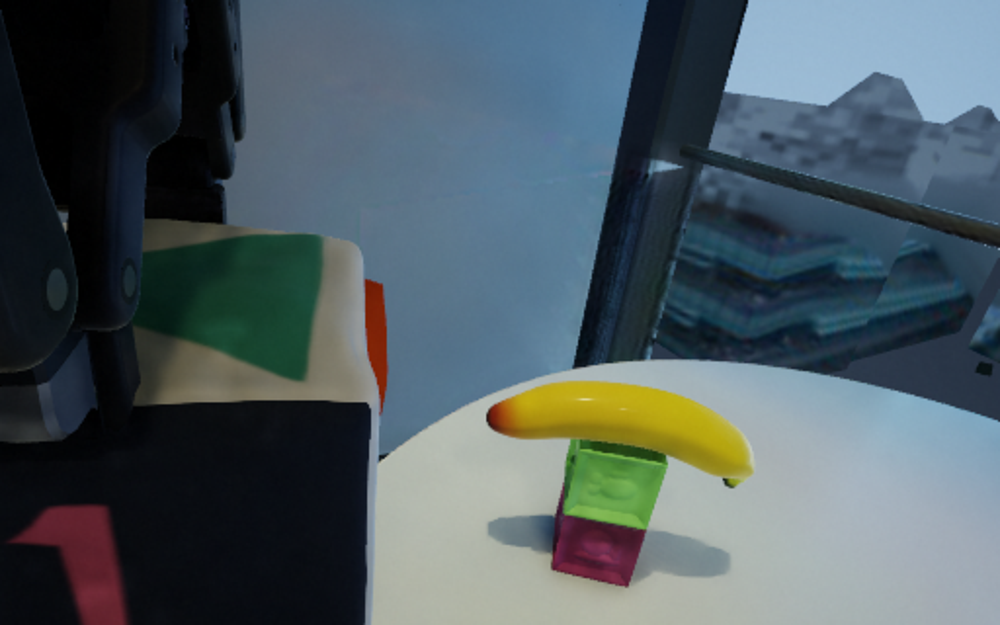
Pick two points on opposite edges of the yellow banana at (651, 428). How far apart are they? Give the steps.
True span: about 14.9 cm
Edge pixels: (511, 396), (751, 451)
Span in the image = sqrt((751 - 511)^2 + (451 - 396)^2) = 246 px
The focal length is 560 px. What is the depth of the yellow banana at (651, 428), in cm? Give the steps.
Distance = focal length * true span / span in the image = 560 * 14.9 / 246 = 33.9 cm
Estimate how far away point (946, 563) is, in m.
0.444
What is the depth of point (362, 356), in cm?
10.1
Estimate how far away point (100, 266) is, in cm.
6.4
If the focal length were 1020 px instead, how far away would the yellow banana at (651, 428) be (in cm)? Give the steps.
Distance = focal length * true span / span in the image = 1020 * 14.9 / 246 = 61.8 cm
